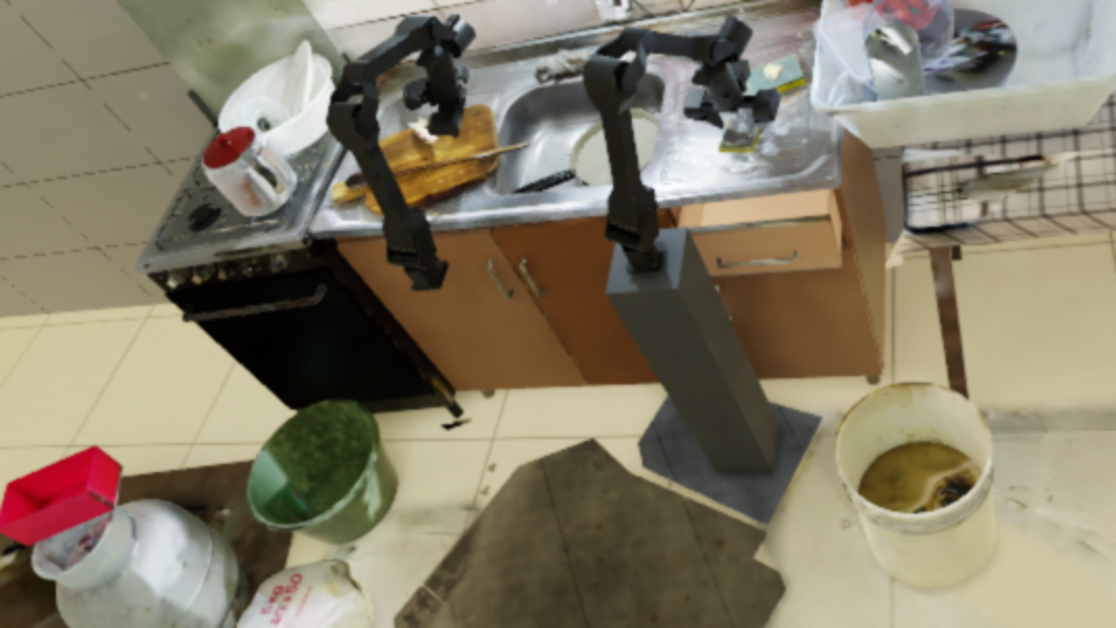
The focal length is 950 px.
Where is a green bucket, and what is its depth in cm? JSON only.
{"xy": [296, 477], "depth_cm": 263.1}
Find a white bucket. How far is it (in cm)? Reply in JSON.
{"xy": [890, 458], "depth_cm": 202.6}
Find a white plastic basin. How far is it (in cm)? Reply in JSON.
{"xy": [1058, 75], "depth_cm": 182.4}
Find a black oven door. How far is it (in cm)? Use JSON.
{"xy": [258, 321], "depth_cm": 234.4}
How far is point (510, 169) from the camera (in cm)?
218.8
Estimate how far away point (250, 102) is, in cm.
227.0
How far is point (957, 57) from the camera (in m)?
1.76
